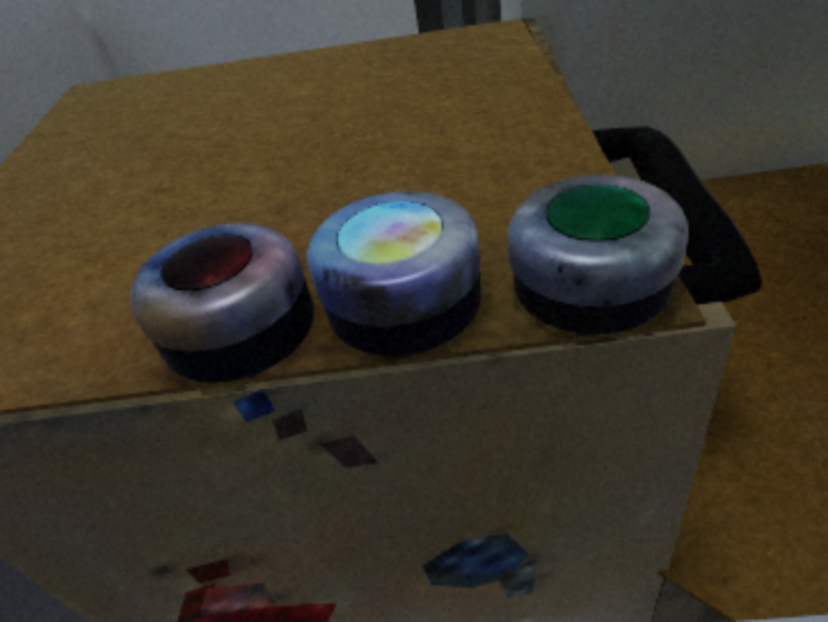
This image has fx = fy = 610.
The range from the camera to the green-topped button located at [554, 259] is 9.2 in.
The physical width of the green-topped button located at [554, 259] comes out to 2.7 in.
